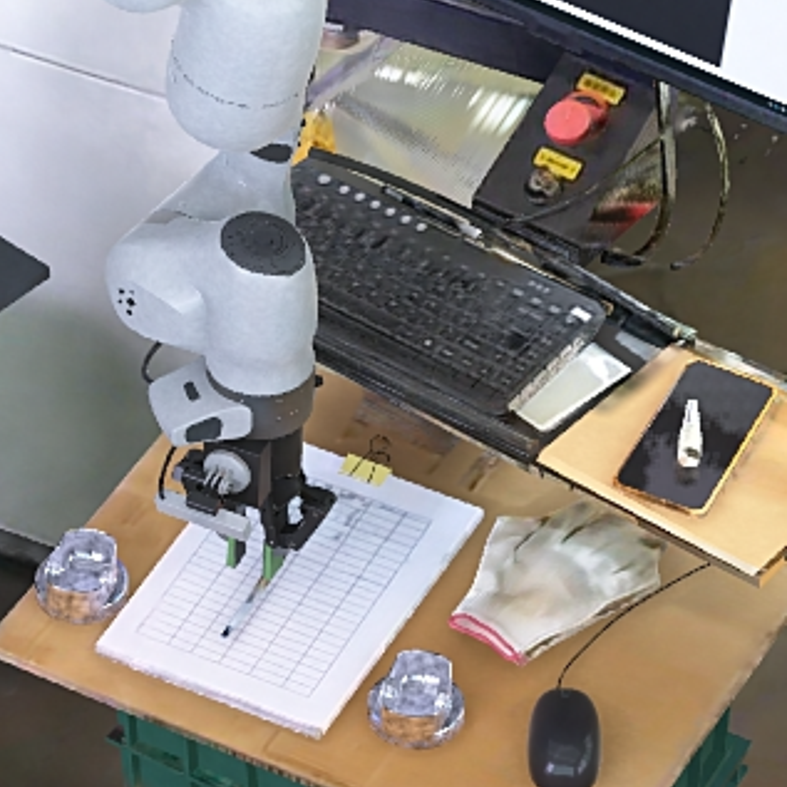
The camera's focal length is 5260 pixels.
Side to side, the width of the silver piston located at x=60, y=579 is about 8 centimetres.
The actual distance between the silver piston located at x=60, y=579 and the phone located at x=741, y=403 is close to 59 centimetres.
